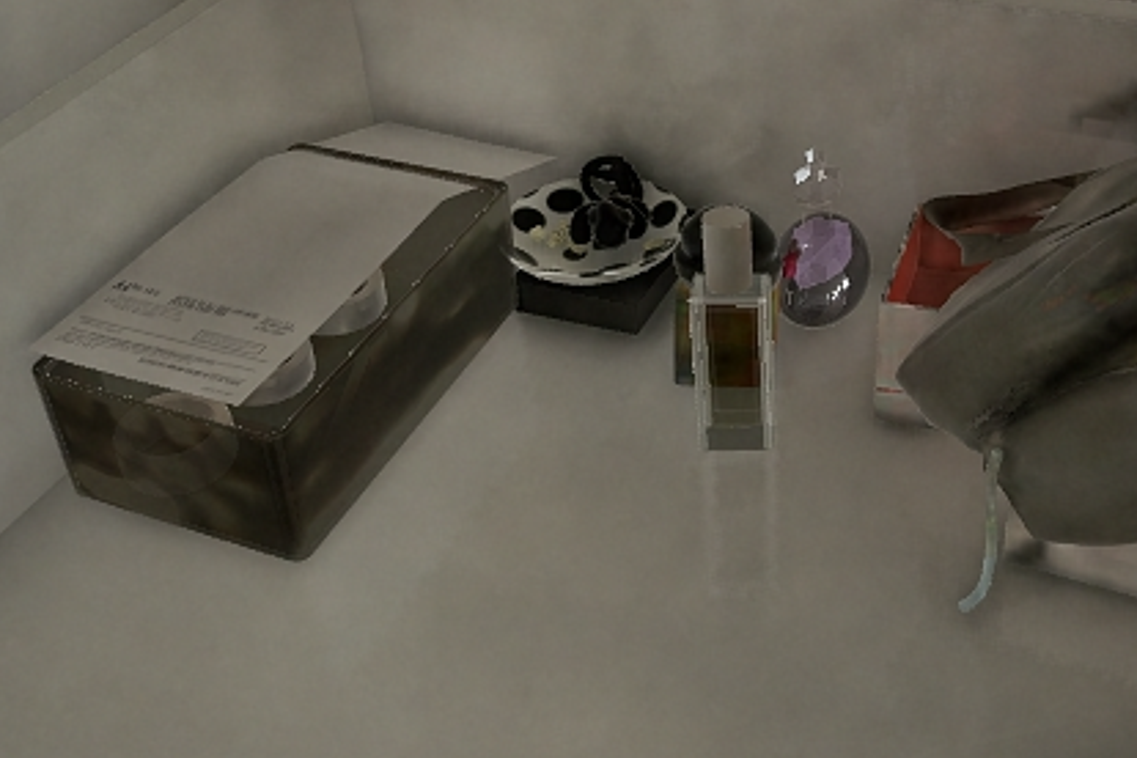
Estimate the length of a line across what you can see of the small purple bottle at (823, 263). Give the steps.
Physical size ≈ 8.4 cm
Edge pixels: (823, 148), (823, 326)
Size in the image = 326 − 148 = 178 px
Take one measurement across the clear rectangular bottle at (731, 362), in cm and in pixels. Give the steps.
Physical size ≈ 3.5 cm
Edge pixels: (692, 364), (774, 360)
Size in the image = √((774 − 692)² + (364 − 360)²) = 82 px
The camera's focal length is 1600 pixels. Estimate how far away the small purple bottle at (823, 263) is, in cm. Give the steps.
Distance = focal length × physical size / size in the image = 1600 × 8.4 / 178 = 75.5 cm
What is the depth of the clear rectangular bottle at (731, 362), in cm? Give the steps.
Distance = focal length × physical size / size in the image = 1600 × 3.5 / 82 = 68.3 cm
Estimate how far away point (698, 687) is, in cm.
59.8
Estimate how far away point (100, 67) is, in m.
0.70
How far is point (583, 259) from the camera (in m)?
0.80
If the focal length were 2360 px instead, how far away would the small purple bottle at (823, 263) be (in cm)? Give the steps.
Distance = focal length × physical size / size in the image = 2360 × 8.4 / 178 = 111.4 cm
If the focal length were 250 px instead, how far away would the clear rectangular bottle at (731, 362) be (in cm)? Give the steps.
Distance = focal length × physical size / size in the image = 250 × 3.5 / 82 = 10.7 cm
